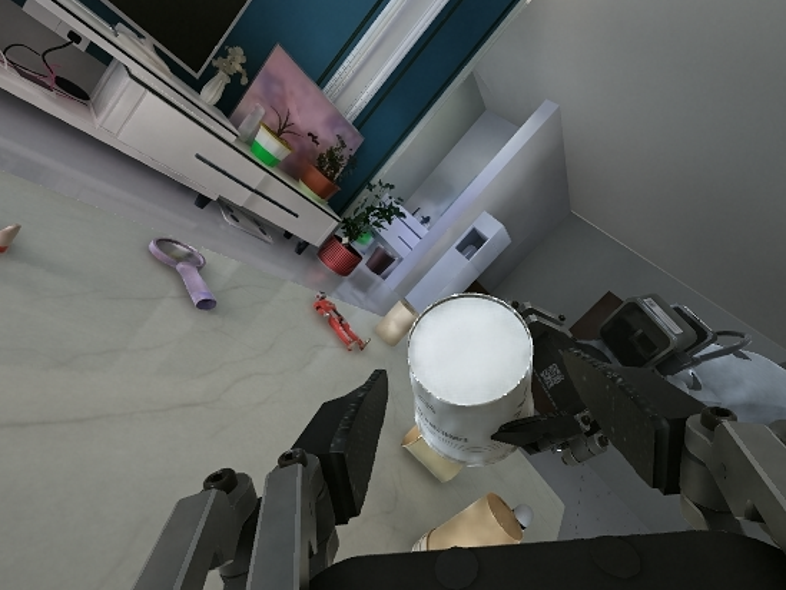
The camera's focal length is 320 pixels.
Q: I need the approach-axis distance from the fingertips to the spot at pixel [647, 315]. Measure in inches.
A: about 2.9 inches
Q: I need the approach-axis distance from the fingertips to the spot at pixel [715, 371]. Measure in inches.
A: about 8.5 inches
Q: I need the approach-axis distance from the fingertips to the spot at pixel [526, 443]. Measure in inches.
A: about 0.6 inches
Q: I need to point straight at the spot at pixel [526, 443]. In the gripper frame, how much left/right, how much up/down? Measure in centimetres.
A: right by 3.0 centimetres / down by 4.7 centimetres
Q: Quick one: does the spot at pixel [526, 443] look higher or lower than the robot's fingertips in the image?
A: lower
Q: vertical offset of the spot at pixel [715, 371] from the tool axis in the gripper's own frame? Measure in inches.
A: down by 3.7 inches
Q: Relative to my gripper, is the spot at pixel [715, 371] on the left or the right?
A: right
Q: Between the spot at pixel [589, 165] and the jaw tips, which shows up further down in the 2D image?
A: the jaw tips
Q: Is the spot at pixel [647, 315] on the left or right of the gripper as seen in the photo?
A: right
